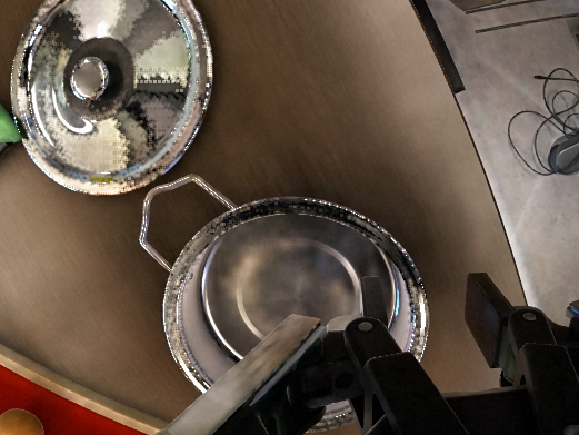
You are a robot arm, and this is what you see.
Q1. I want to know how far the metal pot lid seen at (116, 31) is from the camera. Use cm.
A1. 15.8 centimeters.

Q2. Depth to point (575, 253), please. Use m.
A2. 0.859 meters.

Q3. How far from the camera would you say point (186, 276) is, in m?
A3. 0.153 meters.

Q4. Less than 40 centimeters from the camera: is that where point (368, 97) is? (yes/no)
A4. Yes.

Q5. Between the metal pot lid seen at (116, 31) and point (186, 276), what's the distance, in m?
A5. 0.103 meters.

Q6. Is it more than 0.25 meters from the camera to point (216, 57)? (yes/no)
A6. No.

